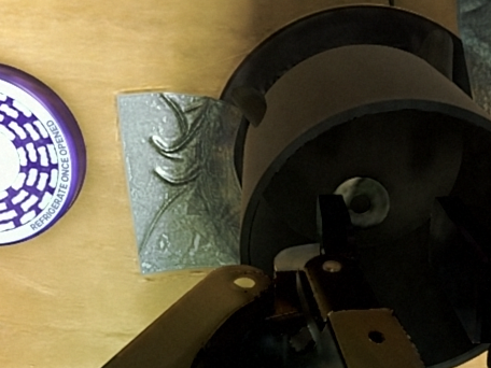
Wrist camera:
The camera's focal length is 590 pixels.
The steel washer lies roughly 4.0 cm from the fingertips.
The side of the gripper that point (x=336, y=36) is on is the left.
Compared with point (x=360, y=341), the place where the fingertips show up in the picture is higher.
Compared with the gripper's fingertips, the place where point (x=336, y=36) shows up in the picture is higher.
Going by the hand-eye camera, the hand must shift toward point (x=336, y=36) up.
